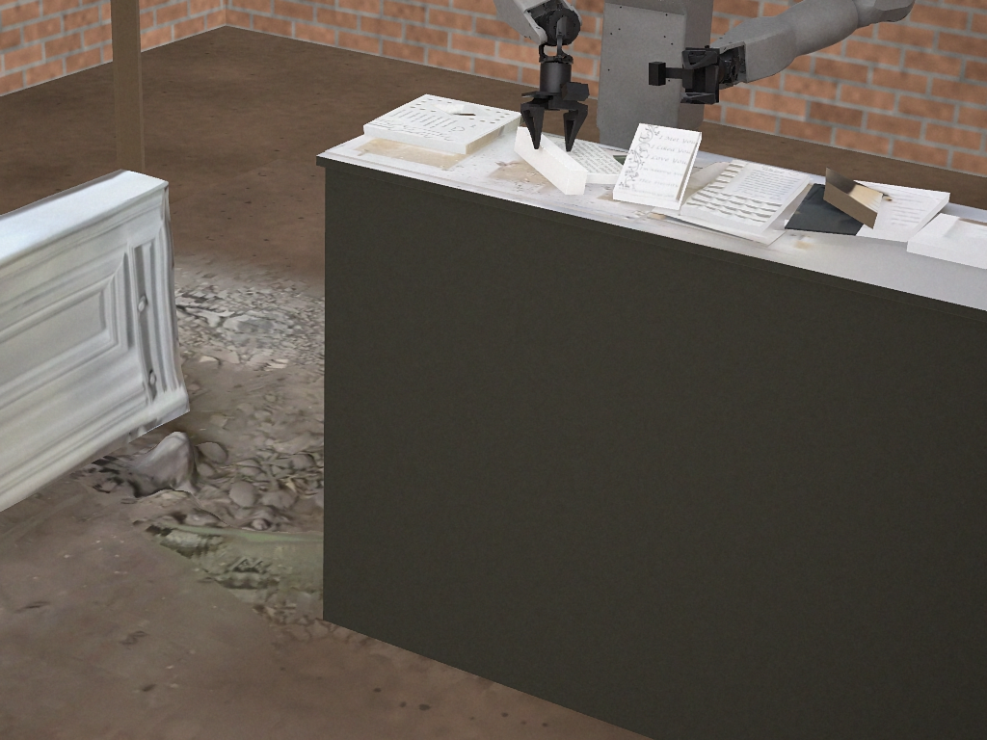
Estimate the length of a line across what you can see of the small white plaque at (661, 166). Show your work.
Physical size ≈ 12.3 cm
Opposite edges: (627, 156), (690, 176)
Size in the image = √((690 − 627)² + (176 − 156)²) = 66 px
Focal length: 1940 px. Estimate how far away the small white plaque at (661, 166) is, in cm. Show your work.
Depth = focal length × physical size ÷ size in the image = 1940 × 12.3 ÷ 66 = 361.5 cm
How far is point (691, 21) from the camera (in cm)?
392.7
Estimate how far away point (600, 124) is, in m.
4.069
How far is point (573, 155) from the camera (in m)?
3.542
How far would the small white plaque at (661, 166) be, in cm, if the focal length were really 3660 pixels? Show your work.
Depth = focal length × physical size ÷ size in the image = 3660 × 12.3 ÷ 66 = 682.1 cm
